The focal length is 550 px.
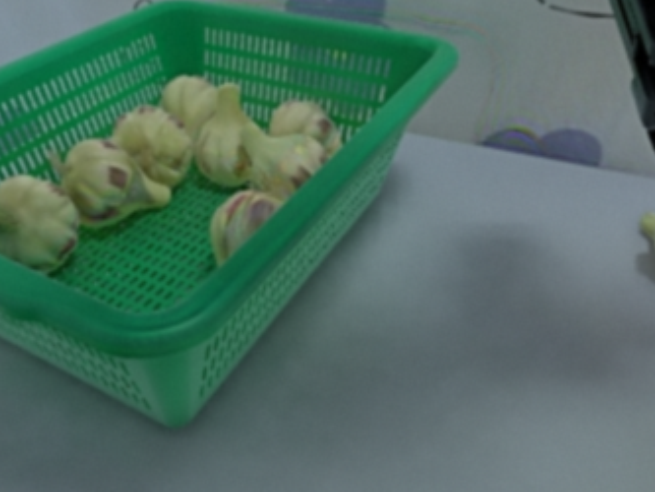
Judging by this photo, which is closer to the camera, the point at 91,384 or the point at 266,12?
the point at 91,384

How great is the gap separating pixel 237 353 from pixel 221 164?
181 millimetres

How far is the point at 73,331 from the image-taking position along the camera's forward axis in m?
0.188

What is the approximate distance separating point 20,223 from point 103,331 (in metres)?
0.194

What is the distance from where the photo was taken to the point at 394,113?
12.94 inches

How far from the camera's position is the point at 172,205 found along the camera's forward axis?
434 mm

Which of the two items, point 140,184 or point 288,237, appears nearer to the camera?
point 288,237

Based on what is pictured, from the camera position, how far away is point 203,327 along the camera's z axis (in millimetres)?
191

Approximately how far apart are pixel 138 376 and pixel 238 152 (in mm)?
234

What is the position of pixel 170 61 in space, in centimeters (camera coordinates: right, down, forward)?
(-14.5, -16.2, 50.6)

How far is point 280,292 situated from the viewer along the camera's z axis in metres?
0.329

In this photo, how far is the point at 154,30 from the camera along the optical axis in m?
0.485

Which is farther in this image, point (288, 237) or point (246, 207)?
point (246, 207)

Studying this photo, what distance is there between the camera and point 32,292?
19.6 centimetres

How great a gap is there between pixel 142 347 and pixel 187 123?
323 mm

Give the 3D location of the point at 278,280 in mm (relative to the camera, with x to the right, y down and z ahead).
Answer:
(-30, 20, 309)

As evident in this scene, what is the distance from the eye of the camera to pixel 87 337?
185mm

